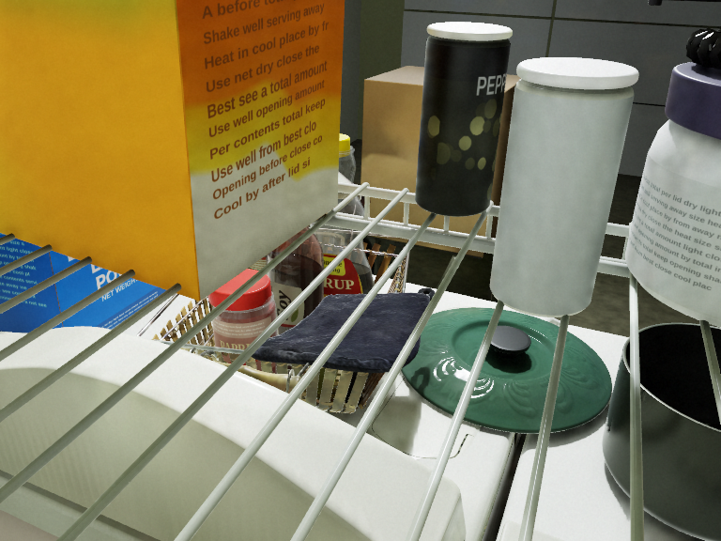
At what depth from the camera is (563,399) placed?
67.6 centimetres

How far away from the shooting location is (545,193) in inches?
9.00

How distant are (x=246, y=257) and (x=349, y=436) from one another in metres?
0.23

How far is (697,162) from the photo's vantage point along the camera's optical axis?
23.3 cm

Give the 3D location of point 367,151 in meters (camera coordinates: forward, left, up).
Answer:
(2.252, -0.025, 0.417)

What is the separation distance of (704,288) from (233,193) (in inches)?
7.36

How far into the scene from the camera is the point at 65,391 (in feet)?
1.60

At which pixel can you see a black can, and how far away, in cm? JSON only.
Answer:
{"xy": [448, 133], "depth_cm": 31.3}

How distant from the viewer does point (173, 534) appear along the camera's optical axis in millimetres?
500

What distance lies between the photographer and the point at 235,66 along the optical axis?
9.66 inches

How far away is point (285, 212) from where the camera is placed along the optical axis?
0.993 ft

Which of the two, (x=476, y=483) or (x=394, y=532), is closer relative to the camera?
(x=394, y=532)

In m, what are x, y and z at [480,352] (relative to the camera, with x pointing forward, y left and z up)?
(0.224, -0.042, -0.029)

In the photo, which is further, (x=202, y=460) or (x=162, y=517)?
(x=162, y=517)

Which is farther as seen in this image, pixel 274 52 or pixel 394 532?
pixel 394 532

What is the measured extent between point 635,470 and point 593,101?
0.12 meters

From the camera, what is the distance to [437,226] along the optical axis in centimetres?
225.4

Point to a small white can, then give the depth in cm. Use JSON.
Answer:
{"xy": [558, 139], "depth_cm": 21.9}

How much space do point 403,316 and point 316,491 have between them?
0.840 feet
